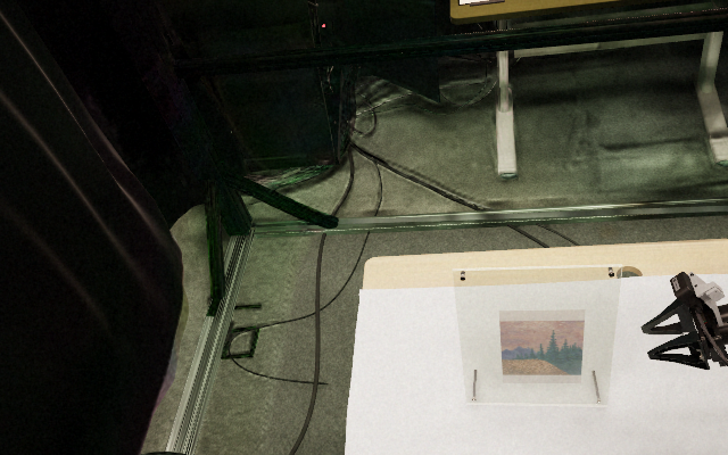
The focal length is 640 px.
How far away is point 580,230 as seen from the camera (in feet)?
7.07

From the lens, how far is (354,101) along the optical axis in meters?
2.71

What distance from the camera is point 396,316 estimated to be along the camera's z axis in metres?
1.32

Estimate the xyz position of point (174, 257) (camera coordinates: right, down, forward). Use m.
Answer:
(-0.622, 0.099, 2.117)

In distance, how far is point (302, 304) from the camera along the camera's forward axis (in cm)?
217.4

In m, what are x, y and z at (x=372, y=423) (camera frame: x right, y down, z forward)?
(0.016, 0.360, 1.180)

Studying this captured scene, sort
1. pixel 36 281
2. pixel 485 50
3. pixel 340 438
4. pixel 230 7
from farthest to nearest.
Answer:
pixel 230 7
pixel 340 438
pixel 485 50
pixel 36 281

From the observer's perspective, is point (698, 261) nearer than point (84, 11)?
Yes

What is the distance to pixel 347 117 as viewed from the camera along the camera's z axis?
275.6 cm

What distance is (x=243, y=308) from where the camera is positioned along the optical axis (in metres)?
2.21

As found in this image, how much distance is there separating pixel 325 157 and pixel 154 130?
0.65m

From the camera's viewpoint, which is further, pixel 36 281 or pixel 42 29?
pixel 42 29

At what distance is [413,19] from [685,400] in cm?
171.6

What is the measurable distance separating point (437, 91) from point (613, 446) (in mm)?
1806

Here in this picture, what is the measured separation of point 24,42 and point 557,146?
1.78m

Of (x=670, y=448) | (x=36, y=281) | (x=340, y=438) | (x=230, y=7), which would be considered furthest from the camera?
(x=230, y=7)

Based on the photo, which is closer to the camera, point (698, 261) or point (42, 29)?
point (698, 261)

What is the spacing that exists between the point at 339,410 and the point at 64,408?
754 millimetres

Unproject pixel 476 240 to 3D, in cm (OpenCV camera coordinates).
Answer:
(38.5, 4.5, 221.0)

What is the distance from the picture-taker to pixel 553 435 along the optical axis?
3.627 feet

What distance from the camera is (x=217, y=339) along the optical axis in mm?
2133

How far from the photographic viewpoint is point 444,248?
2.21 meters

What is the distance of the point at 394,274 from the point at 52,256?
0.80m
